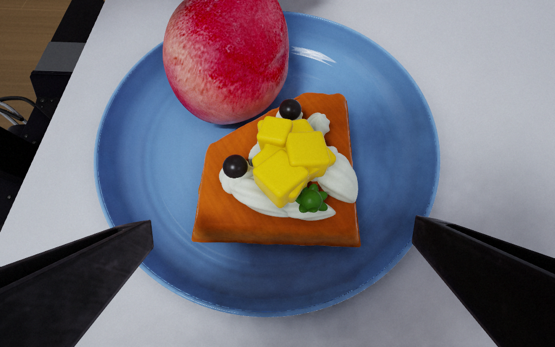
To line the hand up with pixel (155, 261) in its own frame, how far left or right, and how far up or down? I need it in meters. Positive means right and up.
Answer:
-0.063, -0.031
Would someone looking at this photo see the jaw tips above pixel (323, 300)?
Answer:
yes
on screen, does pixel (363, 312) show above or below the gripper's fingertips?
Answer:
below
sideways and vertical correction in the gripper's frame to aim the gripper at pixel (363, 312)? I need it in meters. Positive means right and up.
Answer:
0.046, -0.064
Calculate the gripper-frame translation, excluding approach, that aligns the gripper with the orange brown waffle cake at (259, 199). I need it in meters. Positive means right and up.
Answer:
-0.010, 0.004
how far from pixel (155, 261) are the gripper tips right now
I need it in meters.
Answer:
0.076
